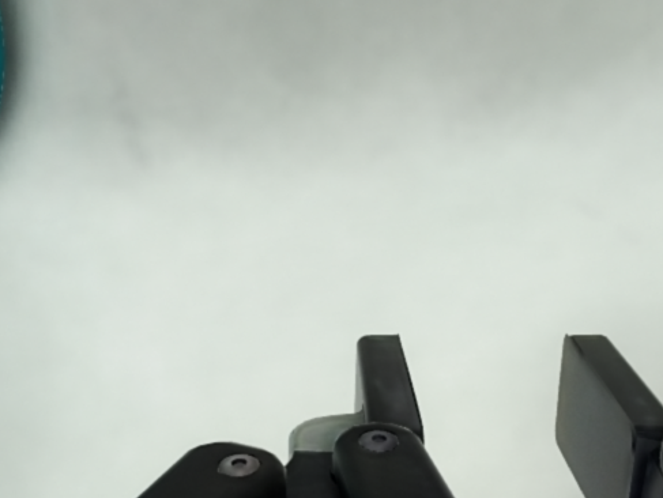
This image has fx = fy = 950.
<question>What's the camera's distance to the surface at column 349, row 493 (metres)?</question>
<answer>Depth: 0.113 m.</answer>
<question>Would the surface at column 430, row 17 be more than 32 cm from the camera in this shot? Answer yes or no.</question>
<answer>No</answer>
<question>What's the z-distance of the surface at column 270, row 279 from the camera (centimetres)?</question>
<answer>The camera is 25.8 cm from the surface at column 270, row 279.</answer>
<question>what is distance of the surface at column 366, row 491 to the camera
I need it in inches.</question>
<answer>Depth: 4.4 in.</answer>
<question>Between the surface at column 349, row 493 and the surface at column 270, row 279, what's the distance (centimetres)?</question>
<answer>approx 14.7 cm</answer>
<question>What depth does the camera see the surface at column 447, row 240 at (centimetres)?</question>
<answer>It's about 25.7 cm away.</answer>
